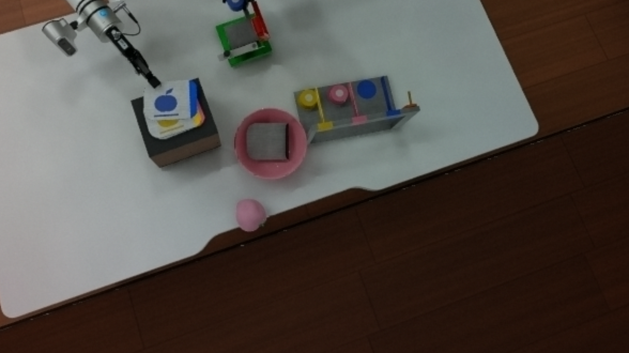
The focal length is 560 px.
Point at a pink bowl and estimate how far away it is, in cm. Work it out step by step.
Location: (284, 169)
Edges: (234, 143), (307, 143)
Apparent size = 307 − 234 = 73 px
Physical size ≈ 15.0 cm
Distance = focal length × physical size ÷ apparent size = 560 × 15.0 ÷ 73 = 115.1 cm
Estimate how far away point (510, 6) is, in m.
2.157
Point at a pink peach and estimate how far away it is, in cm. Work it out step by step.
Location: (247, 208)
Edges: (250, 198), (250, 230)
Apparent size = 230 − 198 = 32 px
Physical size ≈ 6.3 cm
Distance = focal length × physical size ÷ apparent size = 560 × 6.3 ÷ 32 = 110.2 cm
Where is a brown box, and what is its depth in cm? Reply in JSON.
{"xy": [201, 138], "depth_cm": 108.6}
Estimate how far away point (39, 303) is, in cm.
112.4
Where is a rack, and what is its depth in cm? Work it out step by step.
Location: (370, 111)
Edges: (353, 81), (363, 134)
Apparent size = √((363 − 353)² + (134 − 81)²) = 54 px
Physical size ≈ 12.2 cm
Distance = focal length × physical size ÷ apparent size = 560 × 12.2 ÷ 54 = 126.5 cm
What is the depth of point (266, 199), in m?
1.196
